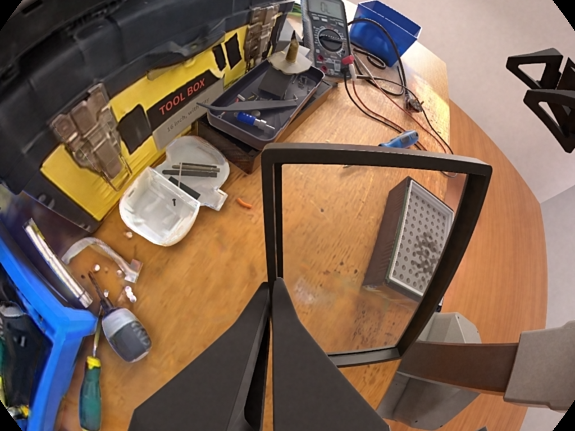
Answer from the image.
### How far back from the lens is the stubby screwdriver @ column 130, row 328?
Approx. 15.0 cm.

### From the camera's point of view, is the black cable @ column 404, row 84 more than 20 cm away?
Yep.

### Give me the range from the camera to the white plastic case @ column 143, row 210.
Approx. 21.5 cm.

